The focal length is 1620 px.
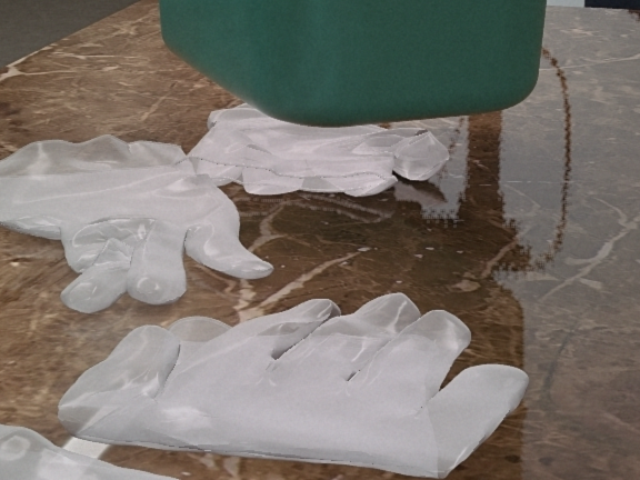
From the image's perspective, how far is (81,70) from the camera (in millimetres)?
1122

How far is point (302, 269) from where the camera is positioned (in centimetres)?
73.7

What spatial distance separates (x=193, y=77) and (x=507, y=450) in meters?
0.595

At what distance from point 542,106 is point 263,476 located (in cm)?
55.0

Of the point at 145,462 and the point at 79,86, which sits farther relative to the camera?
the point at 79,86

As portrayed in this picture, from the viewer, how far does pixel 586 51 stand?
1.204 meters

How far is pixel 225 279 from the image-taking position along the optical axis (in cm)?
72.3

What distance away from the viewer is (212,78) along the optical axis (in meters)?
0.840

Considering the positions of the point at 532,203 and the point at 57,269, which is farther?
the point at 532,203

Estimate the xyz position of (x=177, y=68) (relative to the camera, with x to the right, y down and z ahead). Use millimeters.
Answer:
(-100, -120, 1133)

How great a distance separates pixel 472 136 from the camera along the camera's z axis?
0.967m

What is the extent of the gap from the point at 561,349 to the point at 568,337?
14 mm

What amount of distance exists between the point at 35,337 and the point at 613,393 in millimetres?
231

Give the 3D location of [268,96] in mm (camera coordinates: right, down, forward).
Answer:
(-25, -69, 772)

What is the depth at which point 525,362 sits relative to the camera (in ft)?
2.089

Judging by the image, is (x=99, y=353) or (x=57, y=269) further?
(x=57, y=269)

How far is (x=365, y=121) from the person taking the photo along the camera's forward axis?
0.774 metres
